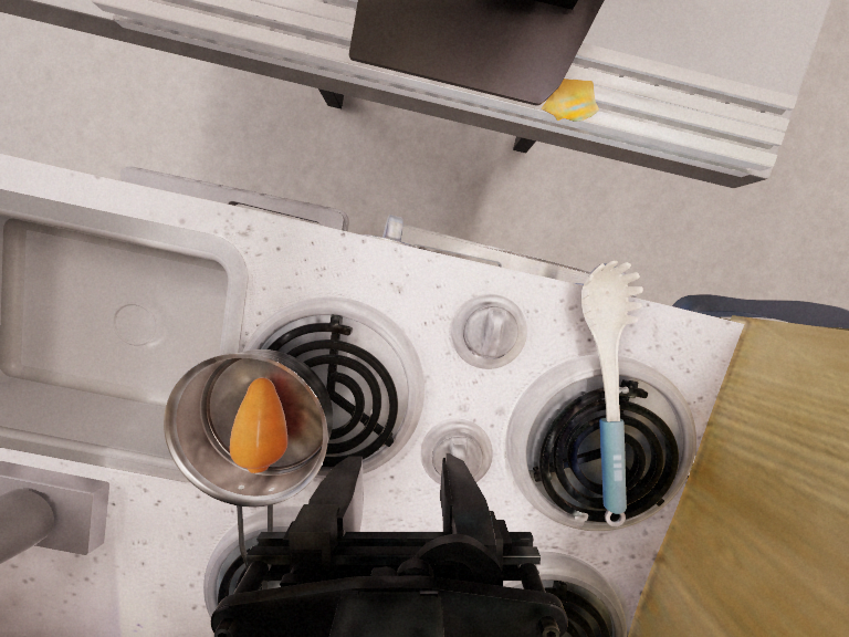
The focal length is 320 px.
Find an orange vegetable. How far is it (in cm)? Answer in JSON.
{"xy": [251, 447], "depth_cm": 18.4}
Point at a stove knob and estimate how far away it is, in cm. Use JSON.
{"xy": [493, 327], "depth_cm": 20.7}
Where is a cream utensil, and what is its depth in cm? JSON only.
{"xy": [609, 320], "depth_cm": 22.0}
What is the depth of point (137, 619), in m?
0.261
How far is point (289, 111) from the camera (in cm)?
76.9
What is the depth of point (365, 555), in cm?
10.6
